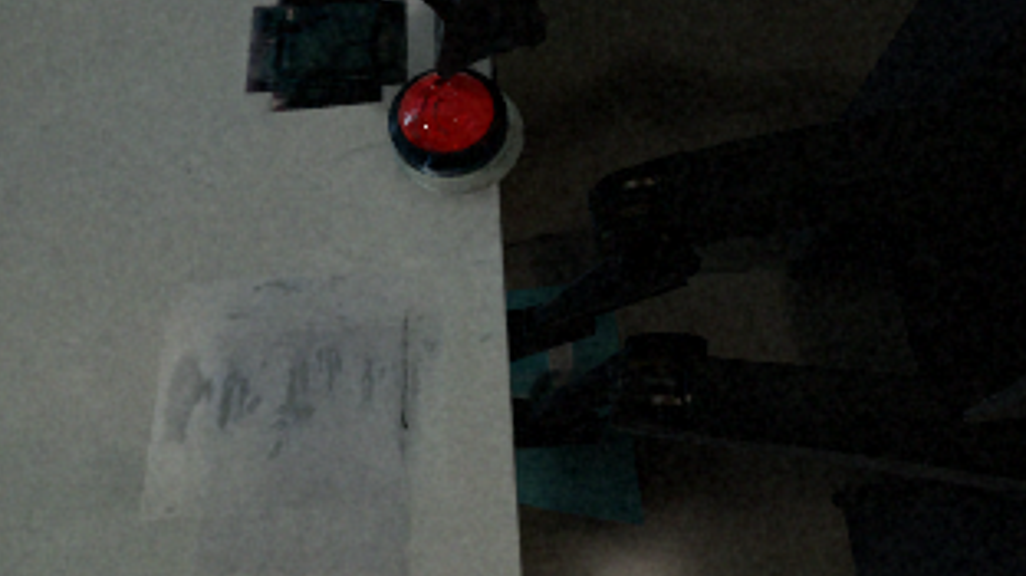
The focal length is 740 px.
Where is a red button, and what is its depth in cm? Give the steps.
Position in the image: (439, 139)
Edge pixels: (388, 131), (522, 131)
Span in the image = 522 - 388 = 134 px
True span ~ 11.4 cm
Distance from the camera = focal length * true span / span in the image = 740 * 11.4 / 134 = 63.0 cm
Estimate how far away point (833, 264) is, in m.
1.281
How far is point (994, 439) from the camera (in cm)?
68.5
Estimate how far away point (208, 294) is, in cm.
60.8
